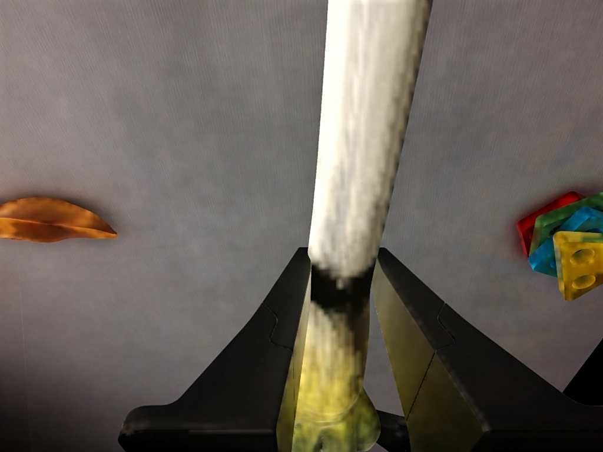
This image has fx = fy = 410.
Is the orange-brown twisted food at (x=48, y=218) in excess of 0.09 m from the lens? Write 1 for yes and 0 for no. 1
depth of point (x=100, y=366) 0.347 m
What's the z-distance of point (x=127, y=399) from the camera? 0.389 m
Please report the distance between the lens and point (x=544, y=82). 0.184 m
